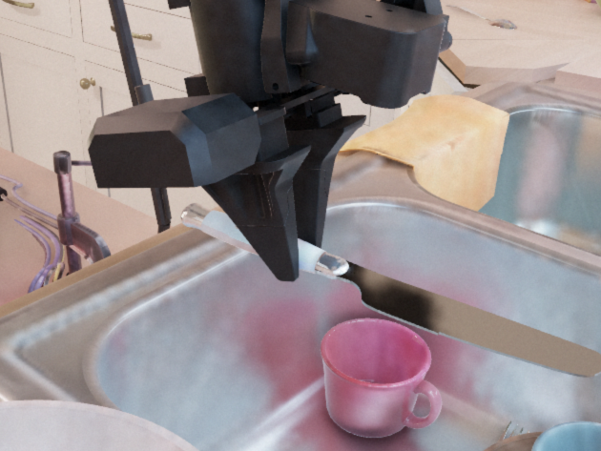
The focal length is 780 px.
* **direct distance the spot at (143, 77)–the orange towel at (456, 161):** 113.6 cm
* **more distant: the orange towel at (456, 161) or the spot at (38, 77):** the spot at (38, 77)
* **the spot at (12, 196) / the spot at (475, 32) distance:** 75.1 cm
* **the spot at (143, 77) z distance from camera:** 182.2 cm
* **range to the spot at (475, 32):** 125.4 cm
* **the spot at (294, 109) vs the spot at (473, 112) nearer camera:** the spot at (294, 109)
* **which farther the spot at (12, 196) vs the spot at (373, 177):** the spot at (12, 196)
